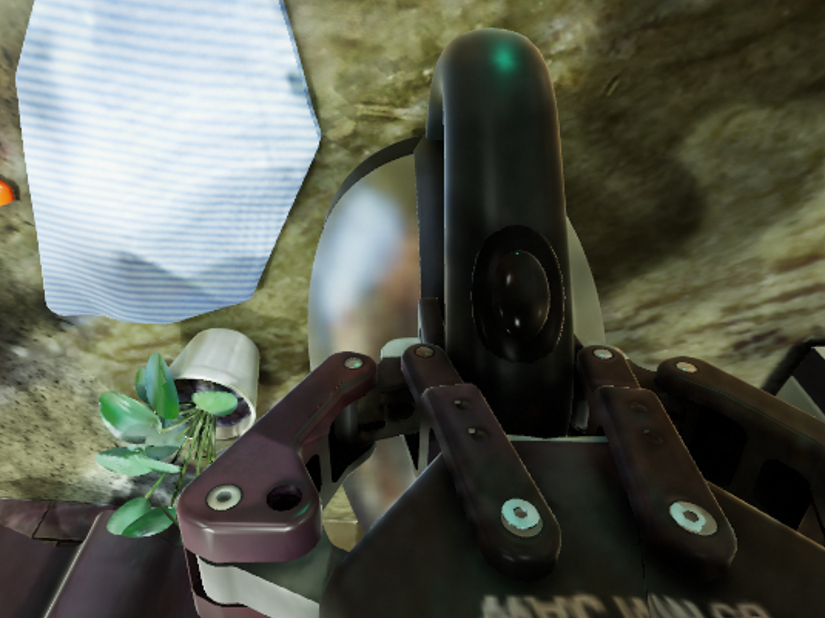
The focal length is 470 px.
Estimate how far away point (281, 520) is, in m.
0.075
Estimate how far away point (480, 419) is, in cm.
9.1
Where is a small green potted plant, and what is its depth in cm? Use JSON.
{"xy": [198, 410], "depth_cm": 35.2}
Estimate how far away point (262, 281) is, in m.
0.359
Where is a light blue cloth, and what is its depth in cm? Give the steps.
Pixel: (116, 57)
Opposite edges: (17, 87), (295, 46)
Apparent size = √((295 − 17)² + (87 − 46)²) = 281 px
True size ≈ 15.3 cm
Depth = focal length × true size / apparent size = 470 × 15.3 / 281 = 25.6 cm
